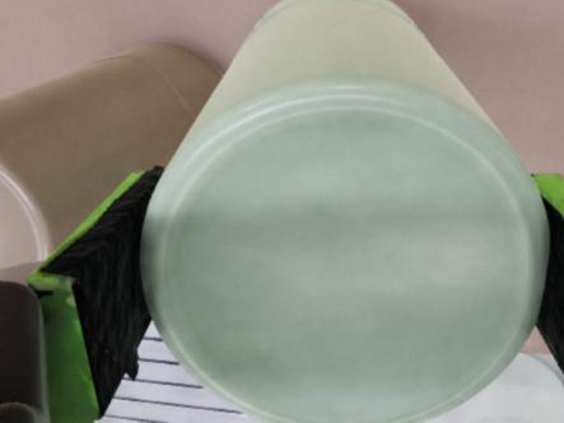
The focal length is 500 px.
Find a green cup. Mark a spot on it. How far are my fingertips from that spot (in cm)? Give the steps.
Where the fingertips would meet: pixel (342, 211), depth ~ 10.5 cm
Green cup: pixel (348, 157), depth ~ 7.4 cm
Ahead = object depth - fingertip depth = 7.4 - 10.5 = -3.1 cm
Right of the fingertips ~ 0.0 cm
Down from the fingertips ~ -1.0 cm
Straight-line distance = sqrt(ahead**2 + right**2 + down**2) = sqrt((-3.1)**2 + 0.0**2 + (-1.0)**2) = 3.3 cm
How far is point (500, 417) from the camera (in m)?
0.42
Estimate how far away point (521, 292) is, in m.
0.08
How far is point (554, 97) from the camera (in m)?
0.27
